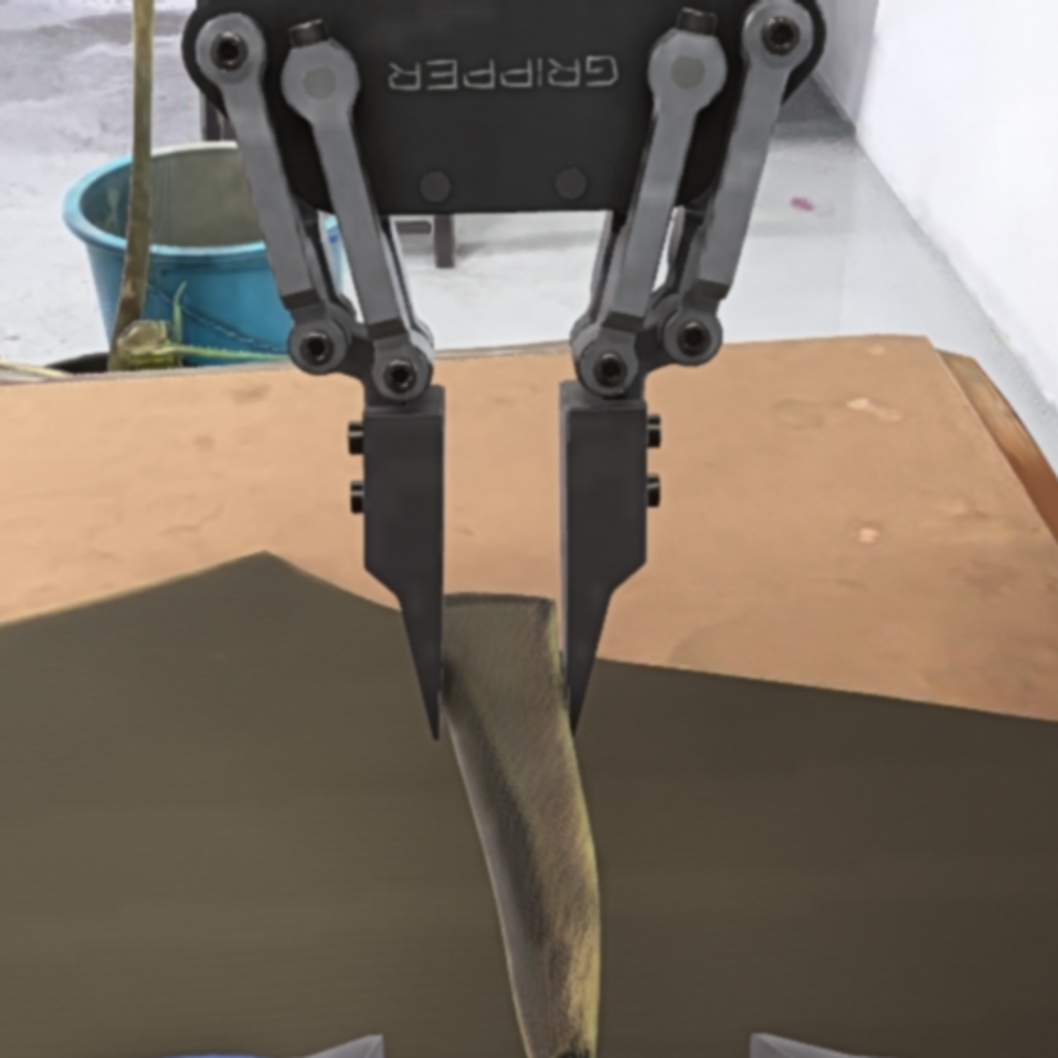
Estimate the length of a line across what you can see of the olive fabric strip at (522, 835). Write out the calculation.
True size ≈ 1.7 cm
Endpoints: (481, 842), (589, 825)
Apparent size = √((589 - 481)² + (842 - 825)²) = 109 px
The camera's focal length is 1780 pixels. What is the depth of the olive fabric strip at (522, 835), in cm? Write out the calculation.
Distance from the camera = focal length · true size / apparent size = 1780 · 1.7 / 109 = 27.8 cm
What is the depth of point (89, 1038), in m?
0.36
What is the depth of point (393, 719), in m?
0.44
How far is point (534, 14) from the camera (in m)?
0.26
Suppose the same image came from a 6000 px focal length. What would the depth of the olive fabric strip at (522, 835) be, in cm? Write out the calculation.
Distance from the camera = focal length · true size / apparent size = 6000 · 1.7 / 109 = 93.6 cm
